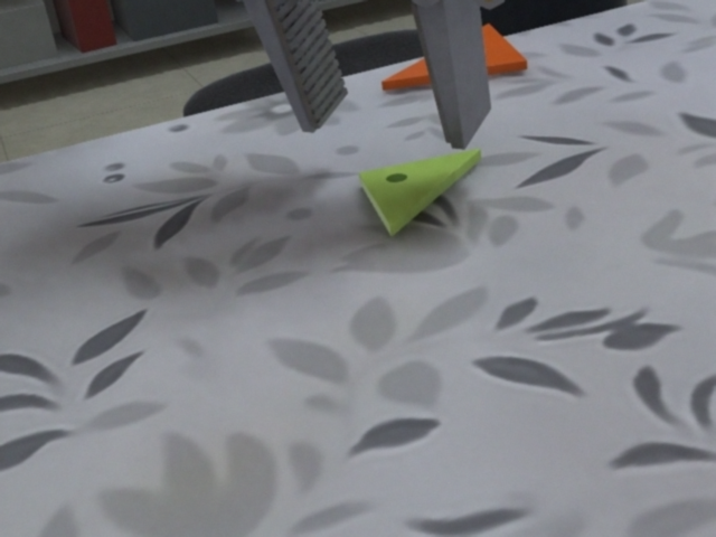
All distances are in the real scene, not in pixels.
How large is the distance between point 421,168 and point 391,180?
1.4 centimetres

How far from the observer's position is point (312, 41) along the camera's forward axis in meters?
0.351

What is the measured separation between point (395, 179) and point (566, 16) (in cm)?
40.1

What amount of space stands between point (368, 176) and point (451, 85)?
0.065m

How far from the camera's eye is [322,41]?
0.354 metres

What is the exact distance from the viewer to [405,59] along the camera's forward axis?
1.395m

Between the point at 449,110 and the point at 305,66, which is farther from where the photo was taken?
the point at 305,66

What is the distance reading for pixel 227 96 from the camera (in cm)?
133.8

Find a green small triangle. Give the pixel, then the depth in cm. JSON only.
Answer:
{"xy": [404, 191], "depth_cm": 35.4}

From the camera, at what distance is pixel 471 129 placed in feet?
1.097

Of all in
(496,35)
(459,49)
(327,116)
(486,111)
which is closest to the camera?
(459,49)

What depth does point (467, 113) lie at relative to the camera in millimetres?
328

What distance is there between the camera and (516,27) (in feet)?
2.352

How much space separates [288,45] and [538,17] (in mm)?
415

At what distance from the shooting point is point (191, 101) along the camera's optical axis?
1.368m

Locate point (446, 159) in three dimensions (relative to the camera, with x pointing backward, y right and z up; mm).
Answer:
(-375, 33, 41)

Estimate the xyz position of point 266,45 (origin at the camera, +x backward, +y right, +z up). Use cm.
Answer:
(-34.2, -3.1, 7.6)

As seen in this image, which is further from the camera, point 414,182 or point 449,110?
point 414,182
